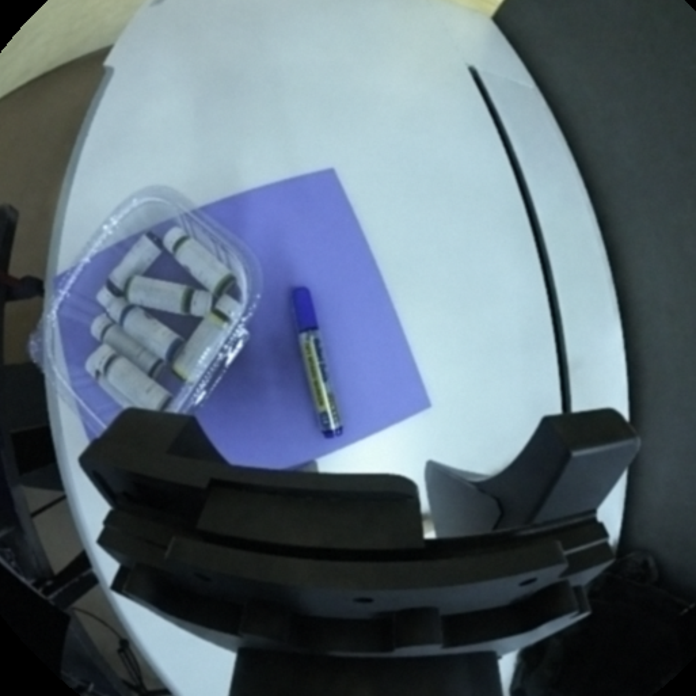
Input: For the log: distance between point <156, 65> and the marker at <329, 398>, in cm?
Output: 50.3 centimetres
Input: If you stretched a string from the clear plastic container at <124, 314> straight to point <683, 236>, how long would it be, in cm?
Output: 61.3 centimetres
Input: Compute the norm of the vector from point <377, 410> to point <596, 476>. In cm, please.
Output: 24.2 centimetres
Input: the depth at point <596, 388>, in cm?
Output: 34.2 centimetres
